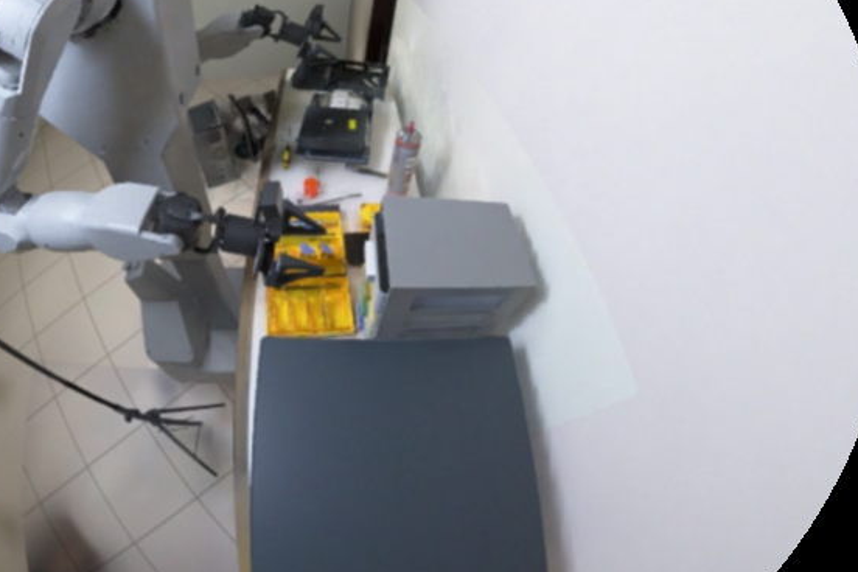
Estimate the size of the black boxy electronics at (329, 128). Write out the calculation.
Actual span ≈ 16.1 cm
Endpoints: (301, 126), (368, 132)
Span in pixels = √((368 - 301)² + (132 - 126)²) = 67 px
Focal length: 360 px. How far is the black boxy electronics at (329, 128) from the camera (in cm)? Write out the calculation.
Depth = focal length · actual span / span in pixels = 360 · 16.1 / 67 = 86.5 cm
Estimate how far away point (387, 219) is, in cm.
45.0
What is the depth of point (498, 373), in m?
0.440
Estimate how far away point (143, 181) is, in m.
0.657
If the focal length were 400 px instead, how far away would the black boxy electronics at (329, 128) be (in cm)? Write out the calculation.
Depth = focal length · actual span / span in pixels = 400 · 16.1 / 67 = 96.1 cm
